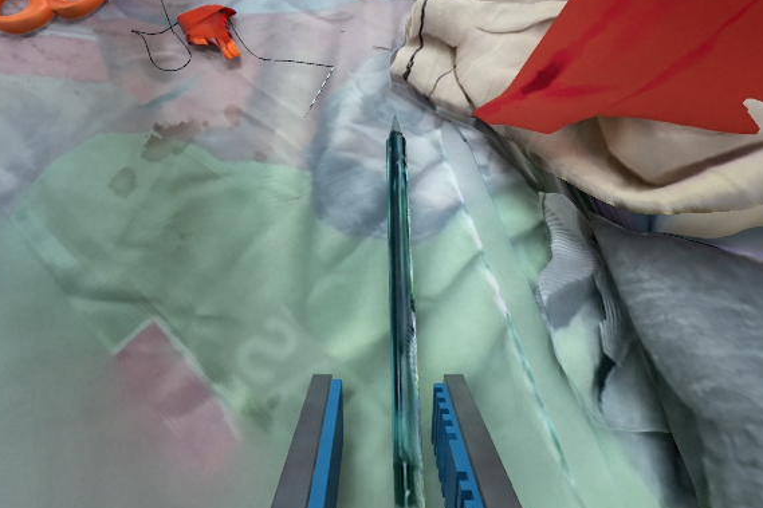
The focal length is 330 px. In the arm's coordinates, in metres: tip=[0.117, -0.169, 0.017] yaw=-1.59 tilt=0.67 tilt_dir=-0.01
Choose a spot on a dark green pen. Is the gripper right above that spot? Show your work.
Dark green pen: pixel (405, 363)
Where the gripper would land: (387, 406)
Offset right in the image ~ 0.006 m
Offset up in the image ~ 0.012 m
Image right, in the arm's axes = (cos(yaw), sin(yaw)) = (cos(-1.59), sin(-1.59)) = (-0.019, -1.000)
Image up, in the arm's axes = (-sin(yaw), cos(yaw)) = (1.000, -0.019)
Move = offset right * image right + offset up * image up = 0.006 * (-0.019, -1.000) + 0.012 * (1.000, -0.019) = (0.012, -0.006) m
Goal = tip + move = (0.117, -0.169) + (0.012, -0.006) = (0.129, -0.175) m
Length of the move = sqrt(0.012**2 + (-0.006)**2) = 0.013 m
Lined up (within 0.02 m)? 0.013 < 0.02, so yes
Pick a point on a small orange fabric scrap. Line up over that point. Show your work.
Small orange fabric scrap: pixel (205, 24)
Where the gripper would land: (387, 406)
Offset right in the image ~ -0.093 m
Offset up in the image ~ 0.180 m
Image right, in the arm's axes = (cos(yaw), sin(yaw)) = (cos(-1.59), sin(-1.59)) = (-0.019, -1.000)
Image up, in the arm's axes = (-sin(yaw), cos(yaw)) = (1.000, -0.019)
Move = offset right * image right + offset up * image up = -0.093 * (-0.019, -1.000) + 0.180 * (1.000, -0.019) = (0.182, 0.090) m
Goal = tip + move = (0.117, -0.169) + (0.182, 0.090) = (0.299, -0.079) m
Length of the move = sqrt(0.182**2 + 0.090**2) = 0.203 m
Lined up before moving (within 0.02 m)? 0.203 >= 0.02, so no
